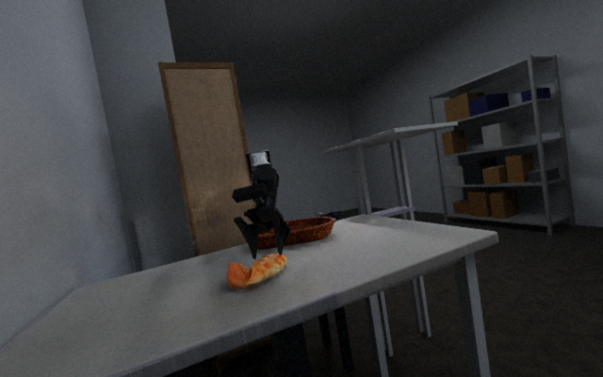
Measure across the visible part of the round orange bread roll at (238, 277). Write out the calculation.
True size ≈ 7.0 cm
Opposite edges: (236, 289), (241, 263)
Size in the image = √((241 − 236)² + (289 − 263)²) = 26 px
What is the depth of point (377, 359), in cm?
129.2
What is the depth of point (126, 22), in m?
1.655
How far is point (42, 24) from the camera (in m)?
0.995
